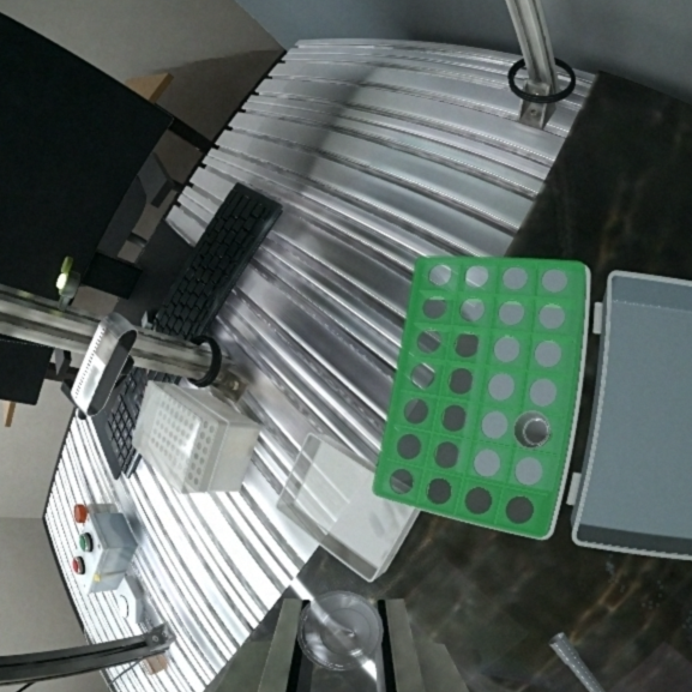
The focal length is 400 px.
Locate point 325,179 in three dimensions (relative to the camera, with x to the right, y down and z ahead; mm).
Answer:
(-24, -196, 439)

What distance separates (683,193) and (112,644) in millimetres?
798

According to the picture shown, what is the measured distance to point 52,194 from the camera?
1.380ft

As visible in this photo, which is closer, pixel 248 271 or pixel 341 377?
pixel 341 377

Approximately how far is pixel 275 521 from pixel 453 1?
607 millimetres

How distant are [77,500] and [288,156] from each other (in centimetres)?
73.9

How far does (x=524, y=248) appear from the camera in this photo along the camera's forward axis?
0.30 m

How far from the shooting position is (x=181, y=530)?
441 mm

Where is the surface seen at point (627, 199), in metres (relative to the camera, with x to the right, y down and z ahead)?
(0.233, -0.124, 0.257)

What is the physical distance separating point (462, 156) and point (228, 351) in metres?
0.34

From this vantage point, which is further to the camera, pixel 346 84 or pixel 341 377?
pixel 346 84

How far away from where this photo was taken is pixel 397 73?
42.6 centimetres

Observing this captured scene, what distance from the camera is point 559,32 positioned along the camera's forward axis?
0.917 ft

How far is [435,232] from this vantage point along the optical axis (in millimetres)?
348

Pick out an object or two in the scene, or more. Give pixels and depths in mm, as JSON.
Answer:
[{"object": "keyboard", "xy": [198, 272], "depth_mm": 492}, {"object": "switch box", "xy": [113, 547], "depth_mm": 450}, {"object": "pipette tip holder", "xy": [487, 341], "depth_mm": 167}, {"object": "translucent lid", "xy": [377, 530], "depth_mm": 309}, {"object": "white pipette tip box", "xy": [203, 458], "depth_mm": 347}]

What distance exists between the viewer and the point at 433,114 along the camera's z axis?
381 millimetres

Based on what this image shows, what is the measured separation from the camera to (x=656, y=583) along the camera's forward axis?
0.18m

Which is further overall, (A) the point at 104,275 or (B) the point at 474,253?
(A) the point at 104,275
